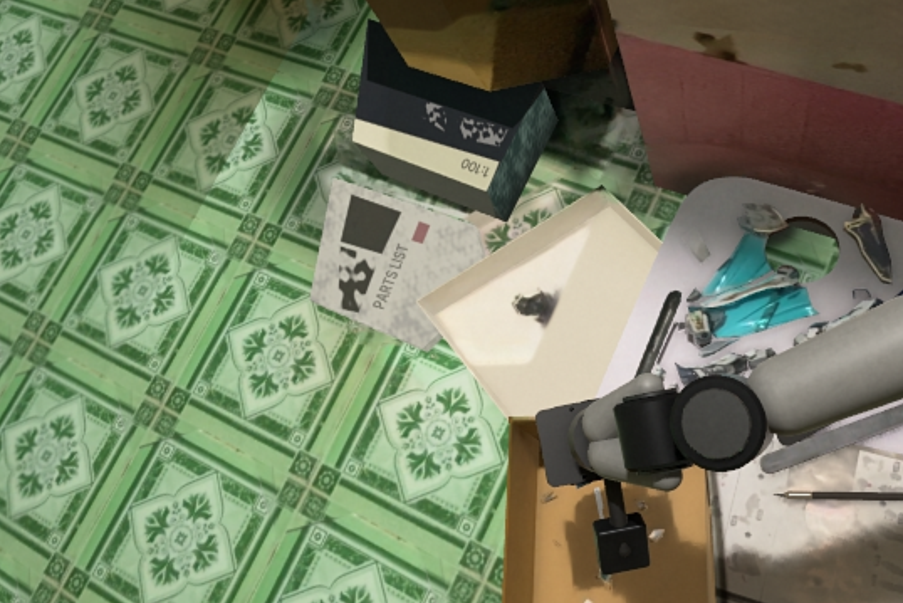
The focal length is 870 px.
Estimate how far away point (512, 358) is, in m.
1.32
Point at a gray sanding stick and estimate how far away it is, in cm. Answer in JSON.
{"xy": [850, 430], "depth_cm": 91.4}
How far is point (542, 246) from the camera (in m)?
1.37
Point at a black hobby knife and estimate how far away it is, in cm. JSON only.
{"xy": [900, 494], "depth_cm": 87.7}
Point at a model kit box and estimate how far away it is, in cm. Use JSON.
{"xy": [472, 126], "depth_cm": 134.2}
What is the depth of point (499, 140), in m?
1.32
